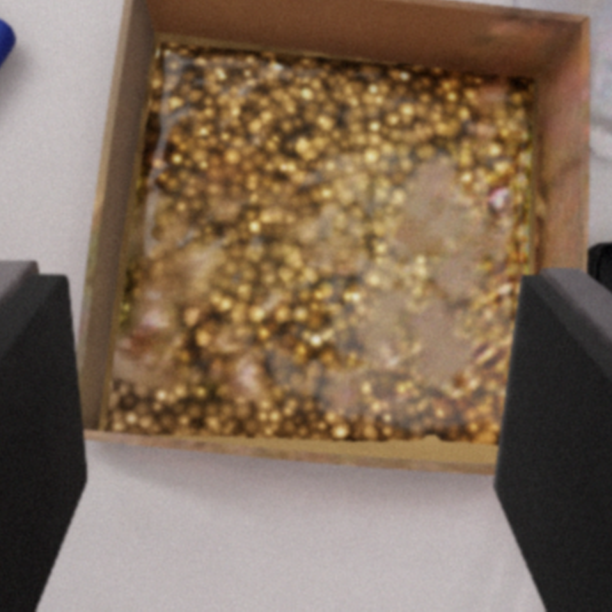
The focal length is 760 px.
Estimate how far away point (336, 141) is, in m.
0.265
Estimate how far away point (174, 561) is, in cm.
23.9
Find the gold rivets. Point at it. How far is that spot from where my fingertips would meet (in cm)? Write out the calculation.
Where the fingertips would meet: at (294, 380), depth ≈ 7.6 cm
Gold rivets: at (389, 188), depth ≈ 26.4 cm
Forward = object depth - fingertip depth = 26.4 - 7.6 = 18.8 cm
Right of the fingertips ≈ 1.9 cm
Down from the fingertips ≈ -4.5 cm
Total distance = √(forward² + right² + down²) = √(18.8² + 1.9² + (-4.5)²) = 19.4 cm
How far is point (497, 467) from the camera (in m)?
0.079
